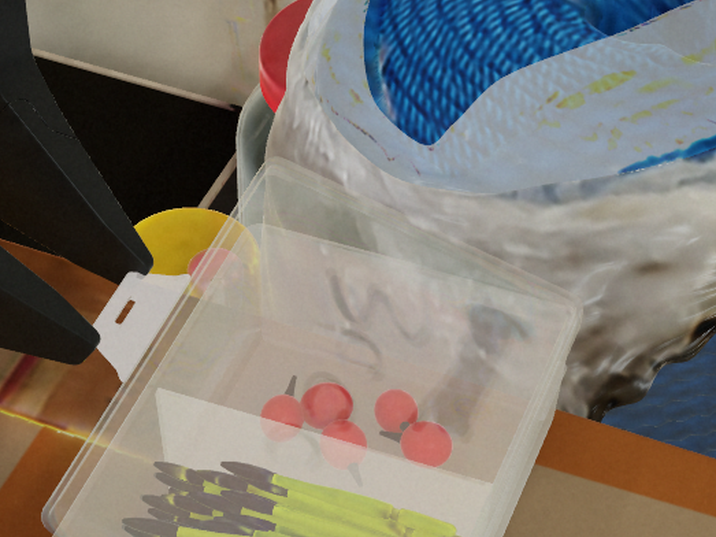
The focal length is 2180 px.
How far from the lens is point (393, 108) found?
666 mm

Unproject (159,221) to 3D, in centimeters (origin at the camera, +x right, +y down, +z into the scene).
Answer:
(-7.6, -1.8, 83.4)

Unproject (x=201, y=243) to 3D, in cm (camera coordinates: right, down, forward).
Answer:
(-5.9, -1.0, 82.3)

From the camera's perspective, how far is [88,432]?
566mm

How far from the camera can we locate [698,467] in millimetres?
560

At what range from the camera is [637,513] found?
0.55 metres

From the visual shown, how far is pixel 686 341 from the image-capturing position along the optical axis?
0.62 m

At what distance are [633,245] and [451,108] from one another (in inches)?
3.00

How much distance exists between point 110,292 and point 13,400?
0.05m

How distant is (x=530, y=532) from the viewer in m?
0.54

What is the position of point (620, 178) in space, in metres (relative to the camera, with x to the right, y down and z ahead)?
(0.075, -0.026, 0.624)

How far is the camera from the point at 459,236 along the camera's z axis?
0.63 meters

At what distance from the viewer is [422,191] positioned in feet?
2.10

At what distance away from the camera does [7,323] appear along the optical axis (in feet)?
1.62

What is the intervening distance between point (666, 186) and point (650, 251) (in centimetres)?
1.9
